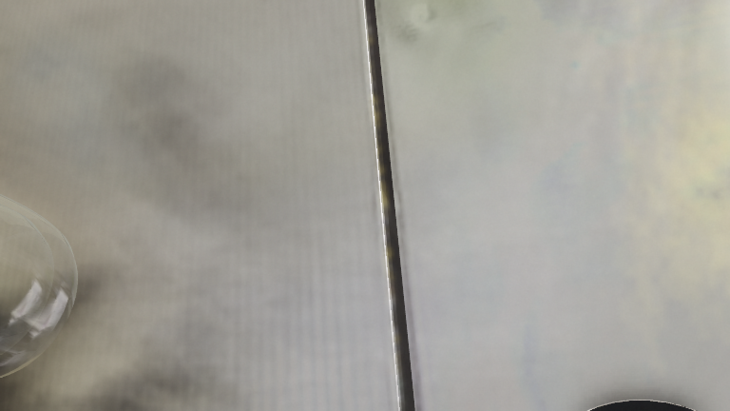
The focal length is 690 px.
Input: What's the range from the camera to the point at (623, 403)? Answer in inches. Answer in a sentence.
Output: The point at (623, 403) sits about 6.7 in away.
Input: What's the distance between the point at (612, 404) and the point at (644, 404)? Answer in inches. Answer in a sentence.
Output: That's roughly 0.3 in.
Input: Work out how far the point at (643, 401) is from the point at (614, 405). Answer in inches. Tell me briefly.
Output: Best guess: 0.3 in.
Input: How far does the point at (643, 401) lie from the point of view of this shot? Answer in inches. Tell me briefly.
Output: 6.7 in.
Input: Is the point at (644, 404) in excess of 5 in from the lens? Reply YES or NO.
Output: YES
